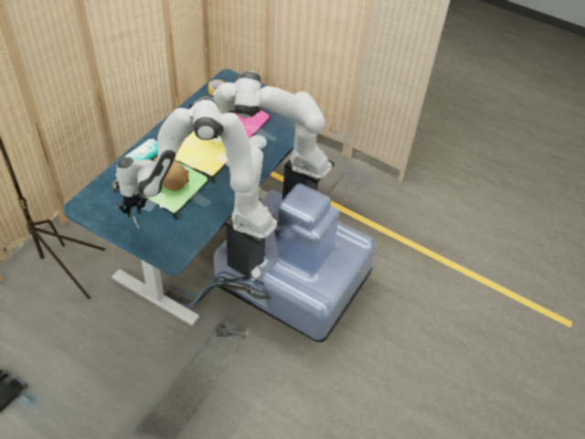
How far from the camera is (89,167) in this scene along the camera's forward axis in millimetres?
4071

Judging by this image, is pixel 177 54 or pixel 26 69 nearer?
pixel 26 69

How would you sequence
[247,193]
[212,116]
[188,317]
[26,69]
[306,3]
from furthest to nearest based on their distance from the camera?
[306,3] > [188,317] > [26,69] > [247,193] > [212,116]

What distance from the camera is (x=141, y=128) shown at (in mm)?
4226

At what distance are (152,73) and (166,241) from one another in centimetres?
133.8

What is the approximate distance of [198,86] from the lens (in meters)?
4.573

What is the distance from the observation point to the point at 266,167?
3473 mm

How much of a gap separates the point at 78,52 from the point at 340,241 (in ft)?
5.728

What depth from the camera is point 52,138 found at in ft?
11.996

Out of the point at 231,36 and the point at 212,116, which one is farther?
the point at 231,36

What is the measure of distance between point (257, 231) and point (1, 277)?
5.362ft

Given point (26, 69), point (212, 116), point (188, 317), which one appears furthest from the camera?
point (188, 317)

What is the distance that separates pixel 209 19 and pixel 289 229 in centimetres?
177.3

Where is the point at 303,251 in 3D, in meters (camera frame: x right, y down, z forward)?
(0.054, 0.160, 3.366)

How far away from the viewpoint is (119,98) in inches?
156.07

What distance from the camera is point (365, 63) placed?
4.008 m

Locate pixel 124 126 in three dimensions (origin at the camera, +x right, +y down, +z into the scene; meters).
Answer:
(-1.049, -0.580, 4.137)

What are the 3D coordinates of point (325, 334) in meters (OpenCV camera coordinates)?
(0.176, 0.604, 3.484)

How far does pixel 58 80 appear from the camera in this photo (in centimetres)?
350.8

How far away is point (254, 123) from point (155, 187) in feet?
3.311

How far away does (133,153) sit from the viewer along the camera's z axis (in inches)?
134.91

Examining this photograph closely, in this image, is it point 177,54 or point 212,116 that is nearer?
point 212,116

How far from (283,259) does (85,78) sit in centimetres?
150.6
